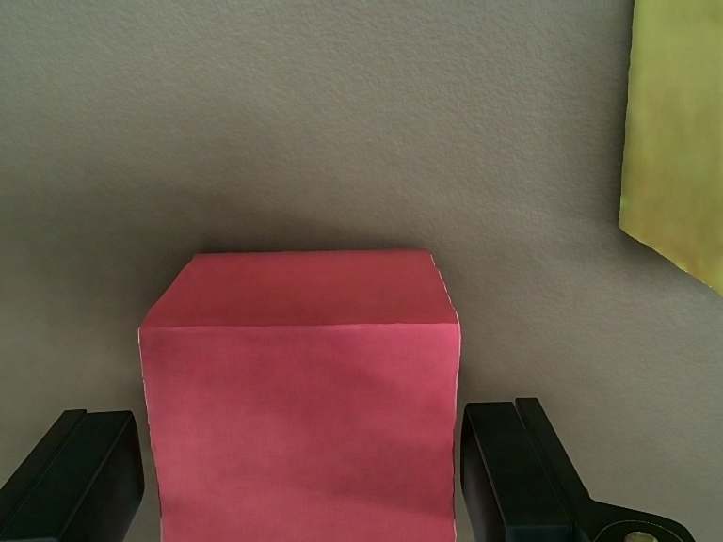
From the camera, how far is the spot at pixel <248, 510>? 5.9 inches
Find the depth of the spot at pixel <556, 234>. 7.8 inches
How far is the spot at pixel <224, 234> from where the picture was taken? 7.7 inches
